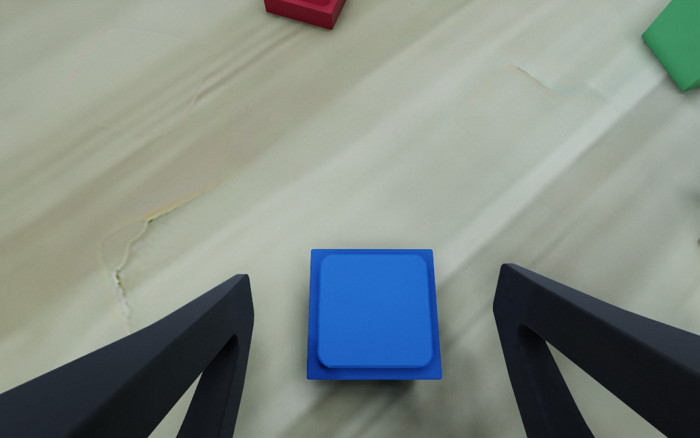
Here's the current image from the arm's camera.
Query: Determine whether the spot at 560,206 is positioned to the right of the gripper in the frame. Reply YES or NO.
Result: YES
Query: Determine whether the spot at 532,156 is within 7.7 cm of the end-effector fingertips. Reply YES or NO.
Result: NO
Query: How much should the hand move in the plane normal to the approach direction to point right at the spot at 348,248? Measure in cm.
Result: left 0.6 cm, down 1.6 cm
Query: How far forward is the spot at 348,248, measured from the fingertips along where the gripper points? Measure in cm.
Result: 4.4 cm
